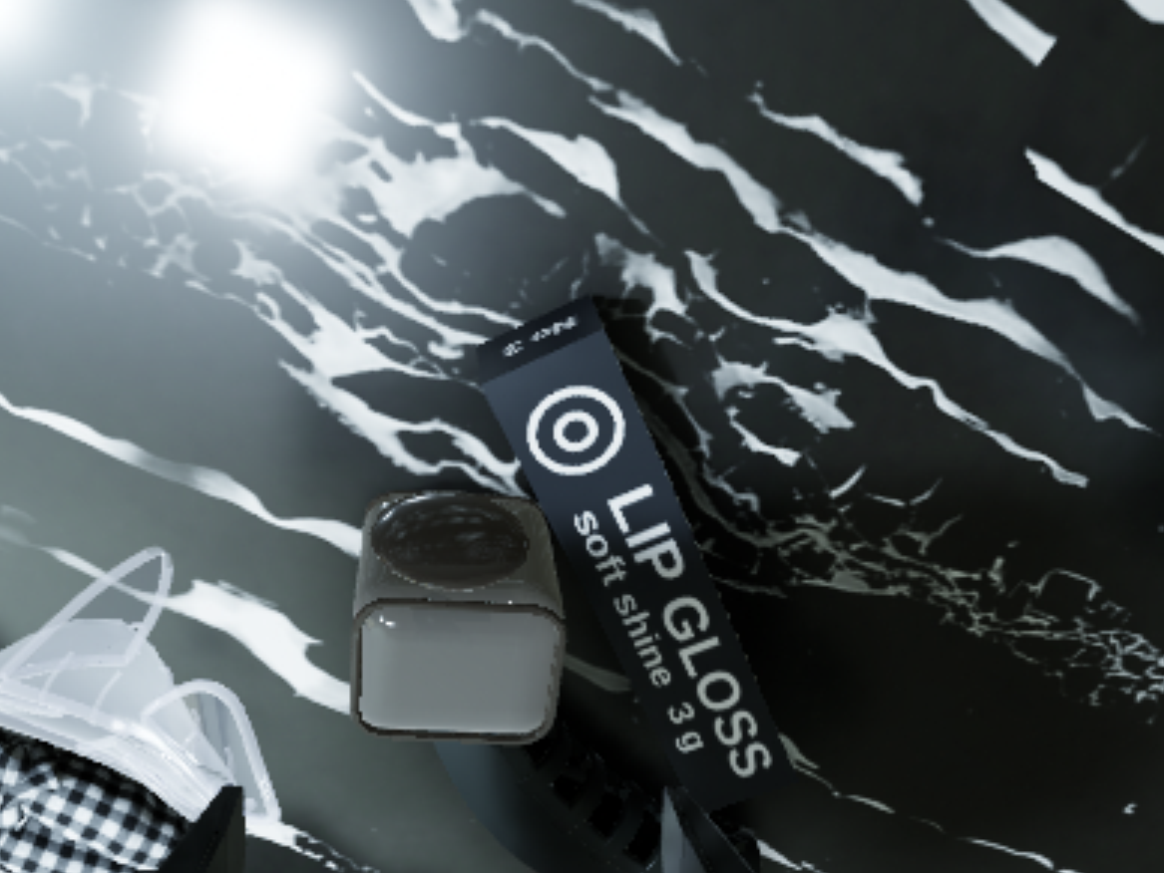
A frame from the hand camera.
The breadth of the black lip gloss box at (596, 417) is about 24 mm.
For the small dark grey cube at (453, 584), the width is 37 mm.
